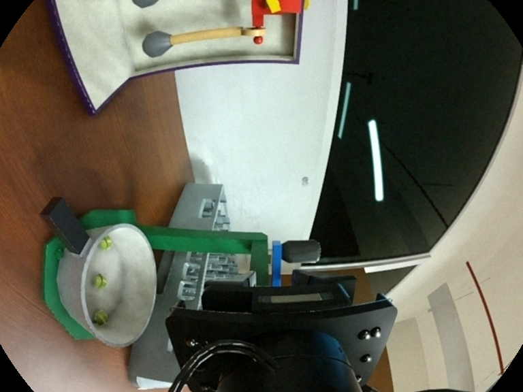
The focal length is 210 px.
In the tool frame, what's the up-or-down component of the offset to the surface at 226,80 from the tool axis?
A) down 30.7 centimeters
B) up 30.7 centimeters
Answer:
B) up 30.7 centimeters
How should I move — left/right, up/down — so the gripper aims at the surface at 102,77?
A) right 20.2 centimeters / down 21.2 centimeters
B) right 20.2 centimeters / up 21.2 centimeters
C) left 20.2 centimeters / up 21.2 centimeters
D) left 20.2 centimeters / down 21.2 centimeters
Answer:
C) left 20.2 centimeters / up 21.2 centimeters
Please report the up or down distance, in the wrist camera image, between the gripper's pointing line and the surface at 161,172.
A) up 9.8 centimeters
B) down 9.8 centimeters
Answer:
A) up 9.8 centimeters
Is the surface at 161,172 left or right of the gripper, and by how much?
A) right 21.3 centimeters
B) left 21.3 centimeters
Answer:
B) left 21.3 centimeters
The surface at 226,80 - right of the hand or not?
A) No
B) Yes
Answer:
A) No
